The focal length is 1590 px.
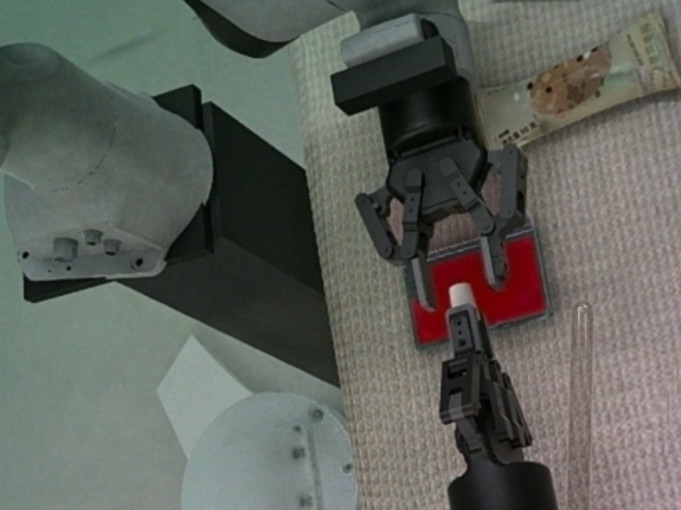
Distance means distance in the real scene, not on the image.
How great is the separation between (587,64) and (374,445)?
36.8cm

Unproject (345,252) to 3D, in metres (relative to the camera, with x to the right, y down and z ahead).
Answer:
(0.004, -0.002, 1.418)

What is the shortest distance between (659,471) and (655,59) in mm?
342

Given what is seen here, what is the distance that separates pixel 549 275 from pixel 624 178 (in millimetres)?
102

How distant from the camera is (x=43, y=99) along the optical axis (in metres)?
1.277

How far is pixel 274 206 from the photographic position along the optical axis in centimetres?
160.6

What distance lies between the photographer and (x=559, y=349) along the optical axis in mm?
1302

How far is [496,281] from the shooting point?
1162 mm

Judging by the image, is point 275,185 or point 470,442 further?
point 275,185

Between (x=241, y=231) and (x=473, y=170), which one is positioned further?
(x=241, y=231)

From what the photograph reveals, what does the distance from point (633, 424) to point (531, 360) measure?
0.339 ft

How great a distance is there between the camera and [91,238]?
144.6cm

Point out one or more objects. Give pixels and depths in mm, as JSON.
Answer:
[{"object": "beige snack packet", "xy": [563, 84], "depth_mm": 1332}, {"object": "transparent glass cylinder", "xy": [578, 381], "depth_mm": 1265}]

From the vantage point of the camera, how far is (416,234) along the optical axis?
47.05 inches

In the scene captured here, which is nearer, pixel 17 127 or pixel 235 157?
pixel 17 127

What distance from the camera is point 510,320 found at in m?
1.320

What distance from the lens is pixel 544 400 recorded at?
4.249 ft

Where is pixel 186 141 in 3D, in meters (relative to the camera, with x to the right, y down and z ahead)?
(-0.142, -0.106, 1.479)
